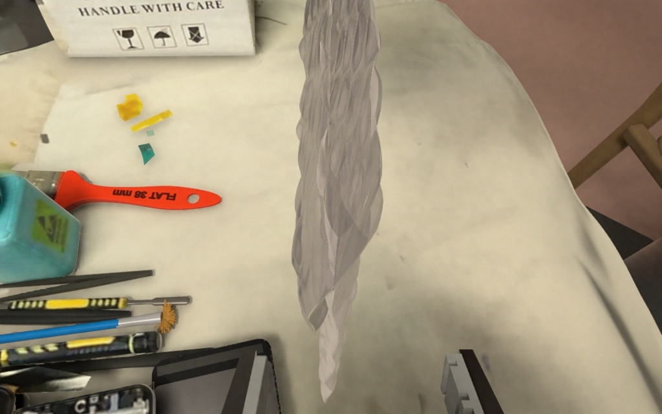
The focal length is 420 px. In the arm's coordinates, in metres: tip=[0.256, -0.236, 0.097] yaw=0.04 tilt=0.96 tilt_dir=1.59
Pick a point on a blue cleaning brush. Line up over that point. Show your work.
Blue cleaning brush: at (168, 317)
Spot straight below the gripper: below the image
Gap right in the image ≈ -0.112 m
Gap up in the image ≈ 0.059 m
Image right, in the arm's axes = (cos(yaw), sin(yaw)) = (cos(0.04), sin(0.04)) = (0.999, 0.040)
Image up, in the arm's axes = (-sin(yaw), cos(yaw)) = (-0.040, 0.999)
Move = gap right × image right + gap up × image up = -0.112 × (0.999, 0.040) + 0.059 × (-0.040, 0.999) = (-0.114, 0.054) m
Target = tip + move = (0.256, -0.236) + (-0.114, 0.054) = (0.142, -0.182) m
Length of the move = √((-0.114)² + 0.054²) = 0.126 m
Lined up before the move (within 0.02 m)? 0.126 ≥ 0.02, so no
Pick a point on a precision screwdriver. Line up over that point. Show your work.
Precision screwdriver: at (33, 356)
Spot straight below the gripper: below the image
Gap right in the image ≈ -0.189 m
Gap up in the image ≈ 0.032 m
Image right, in the arm's axes = (cos(yaw), sin(yaw)) = (cos(0.04), sin(0.04)) = (0.999, 0.040)
Image up, in the arm's axes = (-sin(yaw), cos(yaw)) = (-0.040, 0.999)
Move = gap right × image right + gap up × image up = -0.189 × (0.999, 0.040) + 0.032 × (-0.040, 0.999) = (-0.190, 0.024) m
Target = tip + move = (0.256, -0.236) + (-0.190, 0.024) = (0.066, -0.212) m
Length of the move = √((-0.190)² + 0.024²) = 0.192 m
Lined up before the move (within 0.02 m)? 0.192 ≥ 0.02, so no
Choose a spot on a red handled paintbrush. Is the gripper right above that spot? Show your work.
Red handled paintbrush: at (69, 184)
Spot straight below the gripper: below the image
Gap right in the image ≈ -0.208 m
Gap up in the image ≈ 0.162 m
Image right, in the arm's axes = (cos(yaw), sin(yaw)) = (cos(0.04), sin(0.04)) = (0.999, 0.040)
Image up, in the arm's axes = (-sin(yaw), cos(yaw)) = (-0.040, 0.999)
Move = gap right × image right + gap up × image up = -0.208 × (0.999, 0.040) + 0.162 × (-0.040, 0.999) = (-0.214, 0.154) m
Target = tip + move = (0.256, -0.236) + (-0.214, 0.154) = (0.042, -0.082) m
Length of the move = √((-0.214)² + 0.154²) = 0.264 m
Lined up (within 0.02 m)? 0.264 ≥ 0.02, so no
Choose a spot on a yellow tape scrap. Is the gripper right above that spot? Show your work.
Yellow tape scrap: at (131, 109)
Spot straight below the gripper: below the image
Gap right in the image ≈ -0.179 m
Gap up in the image ≈ 0.243 m
Image right, in the arm's axes = (cos(yaw), sin(yaw)) = (cos(0.04), sin(0.04)) = (0.999, 0.040)
Image up, in the arm's axes = (-sin(yaw), cos(yaw)) = (-0.040, 0.999)
Move = gap right × image right + gap up × image up = -0.179 × (0.999, 0.040) + 0.243 × (-0.040, 0.999) = (-0.189, 0.236) m
Target = tip + move = (0.256, -0.236) + (-0.189, 0.236) = (0.067, 0.000) m
Length of the move = √((-0.189)² + 0.236²) = 0.302 m
Lined up (within 0.02 m)? 0.302 ≥ 0.02, so no
